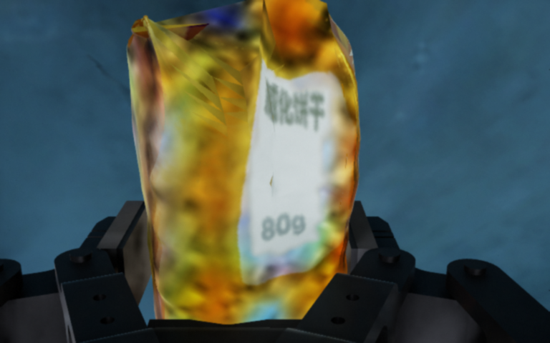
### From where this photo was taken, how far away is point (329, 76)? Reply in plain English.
By my estimate, point (329, 76) is 13.8 centimeters from the camera.

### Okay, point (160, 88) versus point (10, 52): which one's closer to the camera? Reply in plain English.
Of point (10, 52) and point (160, 88), the one nearer the lens is point (160, 88).

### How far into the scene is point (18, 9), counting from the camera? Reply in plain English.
The camera sees point (18, 9) at a depth of 23.5 centimeters.

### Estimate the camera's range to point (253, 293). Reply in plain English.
The depth of point (253, 293) is 16.0 centimeters.

